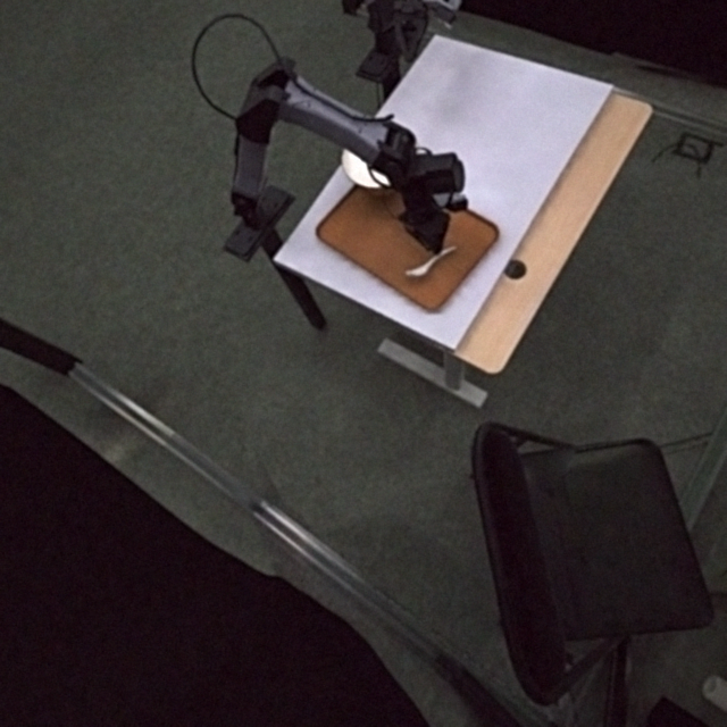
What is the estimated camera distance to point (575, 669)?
0.853 meters

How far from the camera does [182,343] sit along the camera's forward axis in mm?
1870

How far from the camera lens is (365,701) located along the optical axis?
1.044 metres

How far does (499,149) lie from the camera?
1189 millimetres

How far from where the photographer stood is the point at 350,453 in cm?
162.9

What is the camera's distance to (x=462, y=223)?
113.4 centimetres

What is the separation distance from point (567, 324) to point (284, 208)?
103.4 cm

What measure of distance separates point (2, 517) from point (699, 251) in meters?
2.100

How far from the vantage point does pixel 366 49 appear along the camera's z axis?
7.419 ft

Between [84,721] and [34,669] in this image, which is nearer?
[84,721]

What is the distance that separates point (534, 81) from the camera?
1.242m

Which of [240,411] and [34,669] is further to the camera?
[240,411]

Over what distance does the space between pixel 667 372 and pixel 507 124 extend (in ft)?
3.104

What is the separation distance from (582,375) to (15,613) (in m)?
1.551

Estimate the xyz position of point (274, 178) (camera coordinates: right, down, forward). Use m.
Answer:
(-0.380, -0.786, 2.080)

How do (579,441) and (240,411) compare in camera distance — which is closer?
(579,441)

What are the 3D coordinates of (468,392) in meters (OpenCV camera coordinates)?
(0.348, 0.096, 1.616)

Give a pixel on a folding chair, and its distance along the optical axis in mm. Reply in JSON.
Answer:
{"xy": [598, 579], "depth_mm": 1032}
